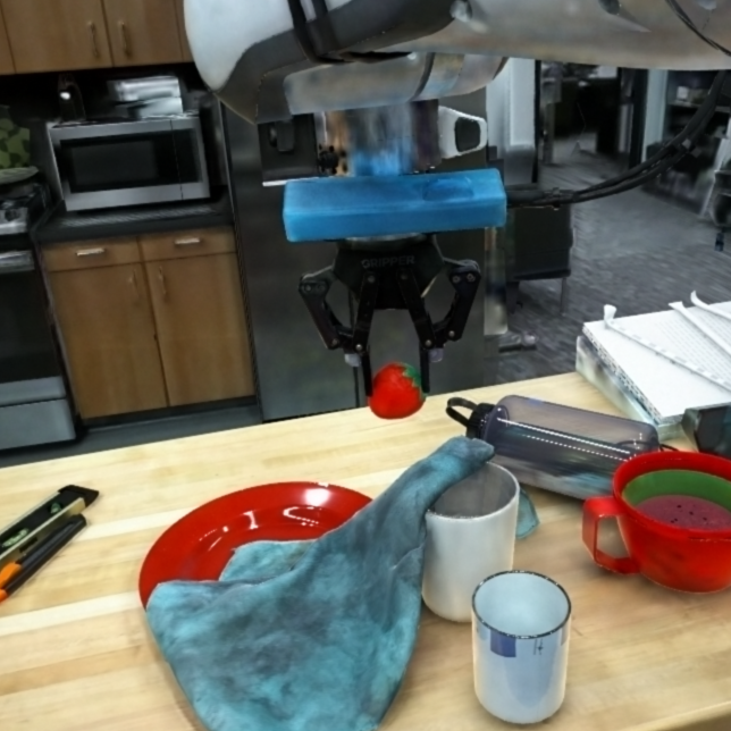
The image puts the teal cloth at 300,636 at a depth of 67 cm.
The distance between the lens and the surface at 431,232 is 50 cm.
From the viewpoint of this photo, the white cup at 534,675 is 57 cm away.
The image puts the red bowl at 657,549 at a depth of 70 cm.
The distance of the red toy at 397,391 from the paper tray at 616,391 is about 52 cm.
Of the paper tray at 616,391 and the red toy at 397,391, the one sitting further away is the paper tray.
